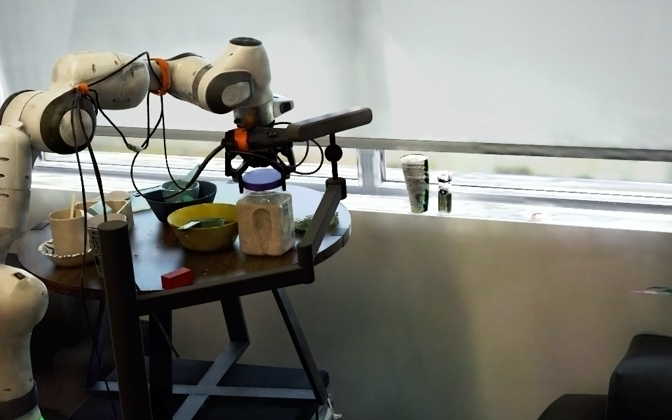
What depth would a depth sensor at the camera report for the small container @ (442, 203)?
3.68m
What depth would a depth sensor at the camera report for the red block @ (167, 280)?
2.75m
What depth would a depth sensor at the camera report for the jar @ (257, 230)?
2.91m
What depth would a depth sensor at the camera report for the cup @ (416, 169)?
3.66m
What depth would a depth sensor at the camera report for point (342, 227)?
3.07m
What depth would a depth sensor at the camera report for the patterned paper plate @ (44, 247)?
2.99m
